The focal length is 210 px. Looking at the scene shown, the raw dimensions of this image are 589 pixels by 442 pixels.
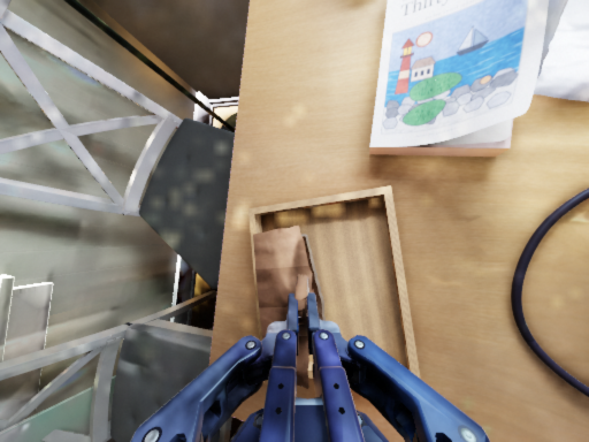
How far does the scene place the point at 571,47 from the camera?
7.84 inches

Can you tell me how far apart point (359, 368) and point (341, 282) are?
143 millimetres

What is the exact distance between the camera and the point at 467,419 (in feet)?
0.267

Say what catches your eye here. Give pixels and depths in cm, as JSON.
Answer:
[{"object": "wooden tray wall", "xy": [334, 198], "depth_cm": 24.4}, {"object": "black cable", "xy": [524, 256], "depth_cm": 20.4}]

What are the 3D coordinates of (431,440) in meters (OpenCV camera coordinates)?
(0.048, 0.077, 0.075)

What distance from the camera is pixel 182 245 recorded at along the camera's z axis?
635 mm

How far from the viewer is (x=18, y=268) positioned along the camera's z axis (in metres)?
0.593

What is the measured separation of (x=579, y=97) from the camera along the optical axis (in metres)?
0.194

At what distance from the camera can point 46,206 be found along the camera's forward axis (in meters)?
0.635

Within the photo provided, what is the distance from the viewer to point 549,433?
196 millimetres

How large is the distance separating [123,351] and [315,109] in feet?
2.961

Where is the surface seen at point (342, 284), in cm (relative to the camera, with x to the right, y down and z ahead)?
(5.6, 7.5, 25.1)

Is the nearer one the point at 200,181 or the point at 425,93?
the point at 425,93

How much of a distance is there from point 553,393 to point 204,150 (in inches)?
30.04

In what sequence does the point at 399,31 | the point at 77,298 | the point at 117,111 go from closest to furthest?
the point at 399,31, the point at 77,298, the point at 117,111

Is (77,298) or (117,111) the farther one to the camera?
(117,111)

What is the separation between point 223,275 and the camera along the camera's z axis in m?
0.309

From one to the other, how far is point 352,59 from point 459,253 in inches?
10.41
